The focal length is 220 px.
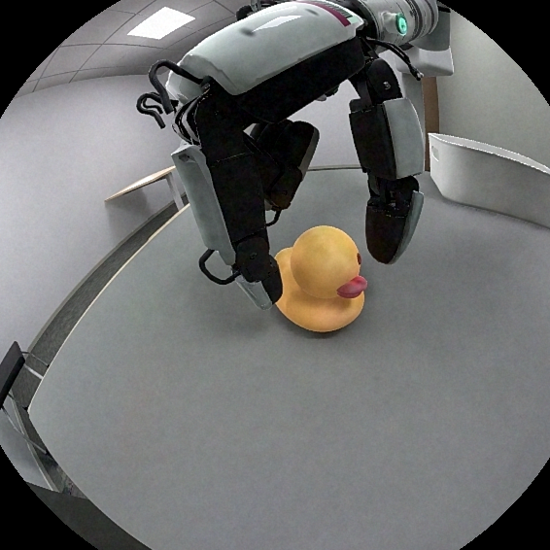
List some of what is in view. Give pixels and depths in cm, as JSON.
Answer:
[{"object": "yellow rubber duck", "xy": [308, 276], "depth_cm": 11.1}, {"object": "white plastic basket", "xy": [515, 195], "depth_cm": 17.1}]

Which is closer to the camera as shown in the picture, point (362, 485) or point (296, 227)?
point (362, 485)

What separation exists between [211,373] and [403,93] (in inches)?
35.70

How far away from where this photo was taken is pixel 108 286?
25.6 centimetres

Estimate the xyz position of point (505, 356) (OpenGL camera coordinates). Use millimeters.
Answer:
(153, -52, -83)

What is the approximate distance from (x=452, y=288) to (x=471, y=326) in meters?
0.039

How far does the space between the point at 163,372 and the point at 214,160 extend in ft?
0.468

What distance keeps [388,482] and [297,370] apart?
8.3 centimetres

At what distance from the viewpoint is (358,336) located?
13.1 centimetres

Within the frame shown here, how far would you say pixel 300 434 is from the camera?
0.092m

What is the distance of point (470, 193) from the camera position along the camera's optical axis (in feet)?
0.716

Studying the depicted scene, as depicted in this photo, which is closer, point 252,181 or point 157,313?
point 252,181

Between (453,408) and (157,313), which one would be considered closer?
(453,408)

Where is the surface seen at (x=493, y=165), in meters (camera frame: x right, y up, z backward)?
(0.293, 0.152, -0.170)

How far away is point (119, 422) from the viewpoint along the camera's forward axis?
0.345ft

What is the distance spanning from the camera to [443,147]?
21.8 centimetres

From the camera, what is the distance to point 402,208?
0.102 m

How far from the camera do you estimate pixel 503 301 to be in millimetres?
112
